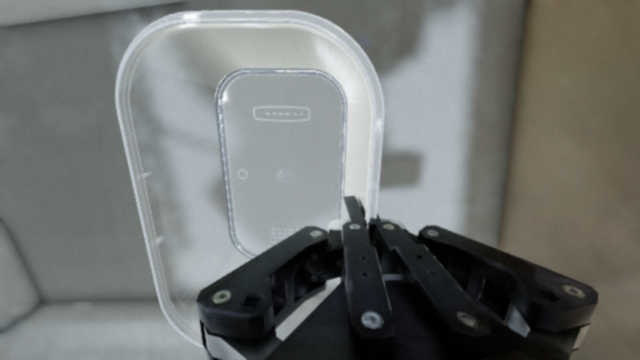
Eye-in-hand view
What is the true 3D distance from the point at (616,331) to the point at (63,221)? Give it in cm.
39.3
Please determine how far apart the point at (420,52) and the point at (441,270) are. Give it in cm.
15.2
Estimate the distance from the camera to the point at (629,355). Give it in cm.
12.3
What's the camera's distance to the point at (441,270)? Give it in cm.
9.2
